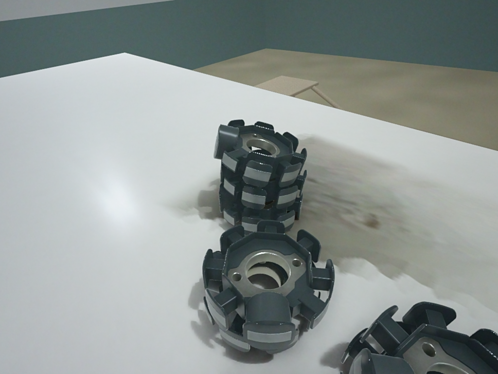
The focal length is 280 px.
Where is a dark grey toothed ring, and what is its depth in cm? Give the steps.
Location: (236, 139)
Edges: (215, 139), (302, 168)
Size in pixels = √((302 - 215)² + (168 - 139)²) = 92 px
Real size ≈ 7.9 cm
Depth = focal length · real size / size in pixels = 280 · 7.9 / 92 = 24.0 cm
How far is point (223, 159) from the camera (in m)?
0.24
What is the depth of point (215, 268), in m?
0.19
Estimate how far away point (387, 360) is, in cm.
12.0
